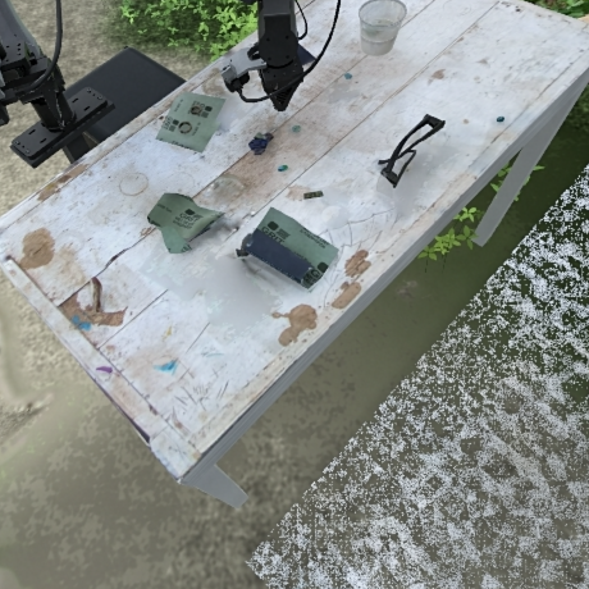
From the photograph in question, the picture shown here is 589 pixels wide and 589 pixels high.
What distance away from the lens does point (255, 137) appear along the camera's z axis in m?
0.844

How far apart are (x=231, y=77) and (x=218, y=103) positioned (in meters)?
0.140

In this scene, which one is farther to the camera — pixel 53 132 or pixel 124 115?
pixel 124 115

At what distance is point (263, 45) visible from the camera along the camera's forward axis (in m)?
0.657

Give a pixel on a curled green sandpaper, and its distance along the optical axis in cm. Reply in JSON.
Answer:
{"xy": [165, 211], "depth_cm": 76.4}

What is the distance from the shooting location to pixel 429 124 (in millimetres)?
795

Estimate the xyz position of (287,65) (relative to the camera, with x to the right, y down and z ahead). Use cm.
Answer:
(-1.9, -37.4, 77.0)

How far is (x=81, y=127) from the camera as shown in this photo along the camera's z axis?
87.5 cm

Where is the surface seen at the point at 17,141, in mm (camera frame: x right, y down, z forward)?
(-547, -301, 843)

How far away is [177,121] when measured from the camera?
881 mm

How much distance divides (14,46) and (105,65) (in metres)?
0.815

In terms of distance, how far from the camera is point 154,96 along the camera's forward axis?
1187 mm

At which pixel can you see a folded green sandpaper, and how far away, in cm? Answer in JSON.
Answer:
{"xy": [279, 231], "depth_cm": 74.6}

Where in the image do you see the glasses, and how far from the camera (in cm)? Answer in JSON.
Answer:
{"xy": [429, 126], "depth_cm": 80.9}

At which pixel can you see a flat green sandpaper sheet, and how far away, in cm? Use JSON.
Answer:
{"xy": [196, 138], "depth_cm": 85.6}

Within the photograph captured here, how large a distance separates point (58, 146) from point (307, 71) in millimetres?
504

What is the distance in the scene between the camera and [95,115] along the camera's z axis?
889mm

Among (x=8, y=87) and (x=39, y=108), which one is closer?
(x=8, y=87)

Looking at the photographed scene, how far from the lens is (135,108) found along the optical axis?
1.167m

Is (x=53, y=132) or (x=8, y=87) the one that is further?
(x=53, y=132)

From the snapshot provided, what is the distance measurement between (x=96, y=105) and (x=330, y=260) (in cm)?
58.5
